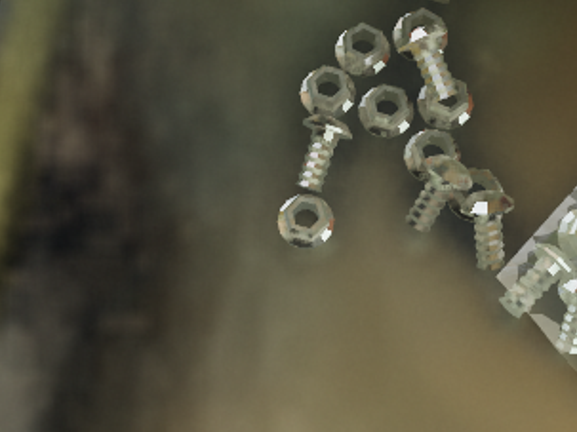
**Question:** For this image, is the point at 397,134 less than 200 millimeters away from the camera?
**Answer:** No

**Question:** So how far away from us is the silver bolt at 480,202 in this picture (millimetres)? Just the number.
**Answer:** 230

**Question:** I want to know how far the point at 320,216 is from the camera. Give it in millimetres. Just the number.
**Answer:** 238

**Question:** How far is the point at 320,216 from the silver bolt at 480,202 (millimetres)? Just the number.
**Answer:** 31

**Question:** the depth at the point at 490,202 (millimetres)? Just the number.
**Answer:** 230

**Question:** Find the depth of the point at 520,311. Give it in millimetres. Just the number.
**Answer:** 232

